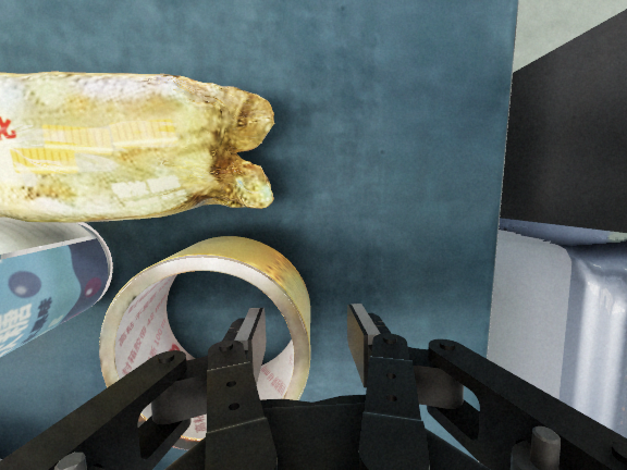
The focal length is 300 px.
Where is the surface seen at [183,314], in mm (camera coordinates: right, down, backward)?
(-78, 48, -179)

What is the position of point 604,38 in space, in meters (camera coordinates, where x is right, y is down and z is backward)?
(0.196, -0.132, -0.205)

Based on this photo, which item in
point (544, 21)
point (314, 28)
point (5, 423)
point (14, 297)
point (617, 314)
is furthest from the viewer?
point (544, 21)

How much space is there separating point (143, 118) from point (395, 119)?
12.6 centimetres

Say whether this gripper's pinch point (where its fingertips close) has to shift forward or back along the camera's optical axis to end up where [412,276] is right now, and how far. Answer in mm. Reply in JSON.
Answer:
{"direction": "forward", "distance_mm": 36}

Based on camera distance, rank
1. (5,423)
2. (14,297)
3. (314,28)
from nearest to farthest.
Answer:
(14,297)
(314,28)
(5,423)

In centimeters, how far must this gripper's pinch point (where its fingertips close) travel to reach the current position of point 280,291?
3.3

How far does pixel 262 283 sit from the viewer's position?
0.126m

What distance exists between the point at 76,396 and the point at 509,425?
0.742ft

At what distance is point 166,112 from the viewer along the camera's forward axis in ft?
0.380

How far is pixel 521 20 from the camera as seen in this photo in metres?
0.879

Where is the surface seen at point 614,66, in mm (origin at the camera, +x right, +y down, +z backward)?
(196, -110, -199)

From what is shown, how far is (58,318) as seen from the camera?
134 millimetres

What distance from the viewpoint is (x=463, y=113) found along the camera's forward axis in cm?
17.2

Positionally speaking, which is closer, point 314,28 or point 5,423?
point 314,28

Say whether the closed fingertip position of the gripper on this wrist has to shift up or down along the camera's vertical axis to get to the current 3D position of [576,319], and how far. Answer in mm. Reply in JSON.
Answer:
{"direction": "down", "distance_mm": 24}

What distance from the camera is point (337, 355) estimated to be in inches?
7.41

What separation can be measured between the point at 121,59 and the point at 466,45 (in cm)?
18.6

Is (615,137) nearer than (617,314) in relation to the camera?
Yes

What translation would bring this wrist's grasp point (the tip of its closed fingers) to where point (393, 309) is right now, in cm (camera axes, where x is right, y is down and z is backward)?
(5.2, 0.0, -3.8)

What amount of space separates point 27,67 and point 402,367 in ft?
0.740

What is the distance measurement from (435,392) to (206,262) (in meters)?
0.097

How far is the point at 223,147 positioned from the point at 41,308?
98 millimetres

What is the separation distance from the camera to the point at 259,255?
14.6cm

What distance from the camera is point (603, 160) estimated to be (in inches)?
8.14

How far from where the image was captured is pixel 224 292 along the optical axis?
0.179 meters

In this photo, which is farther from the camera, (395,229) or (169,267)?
(395,229)
